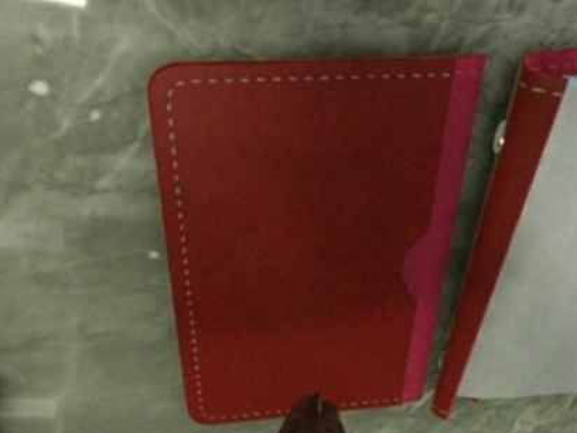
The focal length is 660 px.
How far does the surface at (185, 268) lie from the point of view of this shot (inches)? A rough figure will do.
About 6 inches.
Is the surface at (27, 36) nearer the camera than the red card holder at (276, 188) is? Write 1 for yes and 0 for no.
1
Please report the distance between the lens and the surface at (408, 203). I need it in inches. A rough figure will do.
Maybe 6 inches.
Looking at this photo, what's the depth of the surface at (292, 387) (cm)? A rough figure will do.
18 centimetres, roughly.
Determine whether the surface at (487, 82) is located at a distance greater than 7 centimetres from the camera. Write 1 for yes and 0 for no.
1
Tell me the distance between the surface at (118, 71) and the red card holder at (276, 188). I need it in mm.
Roughly 40 millimetres.
